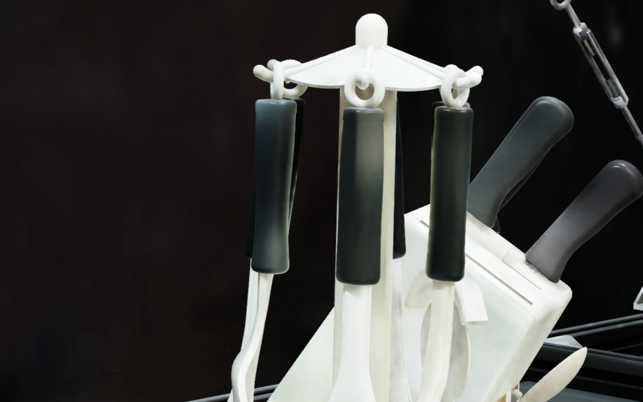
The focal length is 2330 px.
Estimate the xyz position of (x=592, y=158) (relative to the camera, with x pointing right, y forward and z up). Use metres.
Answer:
(0.156, 1.342, 0.024)

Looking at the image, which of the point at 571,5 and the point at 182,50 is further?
the point at 571,5

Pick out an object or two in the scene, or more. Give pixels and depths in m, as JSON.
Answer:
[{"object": "toy kitchen knife", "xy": [491, 185], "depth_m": 0.891}]

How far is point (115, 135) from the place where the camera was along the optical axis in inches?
41.19

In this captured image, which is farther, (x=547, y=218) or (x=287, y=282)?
(x=547, y=218)

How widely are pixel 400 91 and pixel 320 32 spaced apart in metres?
0.07

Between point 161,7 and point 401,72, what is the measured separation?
0.31 m

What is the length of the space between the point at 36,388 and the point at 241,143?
6.48 inches

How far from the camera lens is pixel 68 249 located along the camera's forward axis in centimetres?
103.1

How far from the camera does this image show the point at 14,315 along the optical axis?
3.314 feet

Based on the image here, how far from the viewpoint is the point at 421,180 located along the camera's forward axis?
1221 mm

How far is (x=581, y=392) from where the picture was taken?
4.093 ft

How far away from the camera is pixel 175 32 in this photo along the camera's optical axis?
3.507 ft

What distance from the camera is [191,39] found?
1.08m

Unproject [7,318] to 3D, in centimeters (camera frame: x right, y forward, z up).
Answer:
(-13.6, 100.7, -5.1)

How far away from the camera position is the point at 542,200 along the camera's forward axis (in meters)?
1.31
